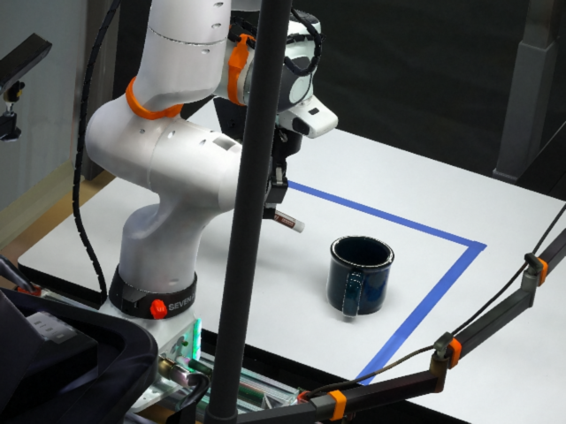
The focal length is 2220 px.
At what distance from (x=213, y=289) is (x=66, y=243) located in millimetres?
266

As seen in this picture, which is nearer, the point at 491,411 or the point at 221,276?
the point at 491,411

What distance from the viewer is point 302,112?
135.58 inches

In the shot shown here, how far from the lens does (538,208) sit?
397.7 cm

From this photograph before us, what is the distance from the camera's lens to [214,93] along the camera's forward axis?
3386mm

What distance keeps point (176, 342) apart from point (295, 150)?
18.14 inches

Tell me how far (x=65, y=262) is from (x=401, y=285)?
555 millimetres

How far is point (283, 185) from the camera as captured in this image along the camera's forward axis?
3488 mm

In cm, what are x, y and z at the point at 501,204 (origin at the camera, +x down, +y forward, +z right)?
(-1.3, 397.3, 39.1)

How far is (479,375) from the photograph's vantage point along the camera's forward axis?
3.478 meters

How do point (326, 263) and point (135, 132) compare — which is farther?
point (326, 263)

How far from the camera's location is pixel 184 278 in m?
3.158

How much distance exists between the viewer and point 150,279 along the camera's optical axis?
3.138 meters

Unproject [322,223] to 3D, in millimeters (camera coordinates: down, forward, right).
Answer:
(19, 3840, 68)

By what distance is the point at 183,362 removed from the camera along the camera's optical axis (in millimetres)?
3192

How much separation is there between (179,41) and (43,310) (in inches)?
16.15

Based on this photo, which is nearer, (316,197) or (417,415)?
(417,415)
